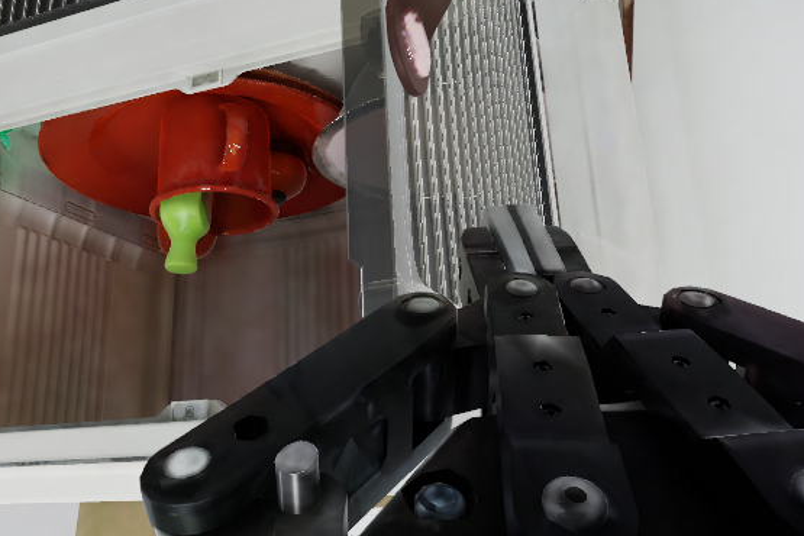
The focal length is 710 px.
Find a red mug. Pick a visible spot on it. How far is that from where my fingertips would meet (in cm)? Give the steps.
Where the fingertips would meet: at (500, 246), depth: about 17.0 cm
Red mug: at (194, 151), depth: about 48.1 cm
Forward = object depth - fingertip depth = 48.1 - 17.0 = 31.1 cm
Right of the fingertips: about -15.5 cm
Down from the fingertips: about -6.5 cm
Straight-line distance = sqrt(forward^2 + right^2 + down^2) = sqrt(31.1^2 + (-15.5)^2 + (-6.5)^2) = 35.4 cm
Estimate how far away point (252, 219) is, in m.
0.542
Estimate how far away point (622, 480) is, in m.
0.073
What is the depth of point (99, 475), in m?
0.360
